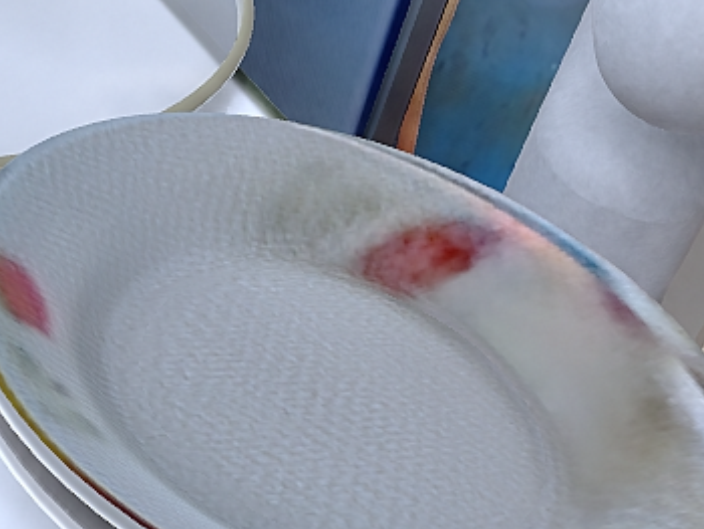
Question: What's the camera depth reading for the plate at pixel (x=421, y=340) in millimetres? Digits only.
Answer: 417

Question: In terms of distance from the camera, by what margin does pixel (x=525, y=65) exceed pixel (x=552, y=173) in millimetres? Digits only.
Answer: 383

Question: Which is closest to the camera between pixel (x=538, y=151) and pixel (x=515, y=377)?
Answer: pixel (x=515, y=377)

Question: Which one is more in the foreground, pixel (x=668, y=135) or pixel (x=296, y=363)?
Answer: pixel (x=296, y=363)

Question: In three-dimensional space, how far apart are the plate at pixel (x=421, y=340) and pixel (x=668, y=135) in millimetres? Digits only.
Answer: 463

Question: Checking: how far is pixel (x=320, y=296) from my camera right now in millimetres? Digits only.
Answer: 419

